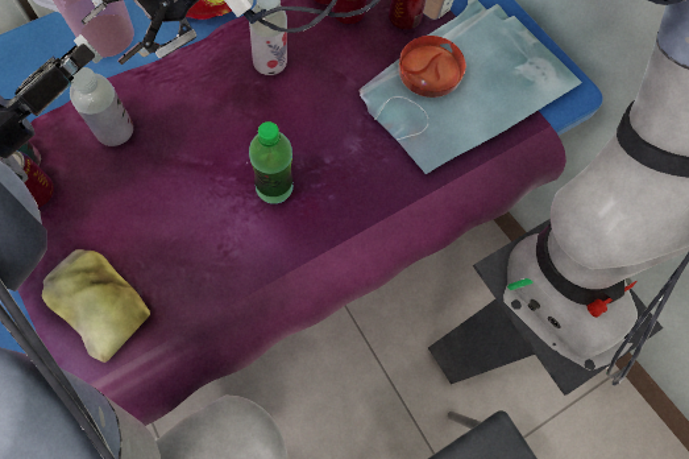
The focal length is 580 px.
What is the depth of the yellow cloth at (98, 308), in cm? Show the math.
Real size: about 16.5 cm
Edge pixels: (58, 263), (127, 339)
Size in pixels = sqrt((127 - 58)^2 + (339 - 263)^2) = 103 px
Depth = focal length * real size / size in pixels = 580 * 16.5 / 103 = 92.9 cm
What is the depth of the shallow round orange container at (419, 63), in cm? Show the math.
Real size: about 12.1 cm
Edge pixels: (399, 66), (466, 66)
Size in pixels = 466 - 399 = 67 px
Depth = focal length * real size / size in pixels = 580 * 12.1 / 67 = 104.7 cm
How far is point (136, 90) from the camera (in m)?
1.086
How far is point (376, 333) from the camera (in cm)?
163.6
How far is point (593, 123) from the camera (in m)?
1.210
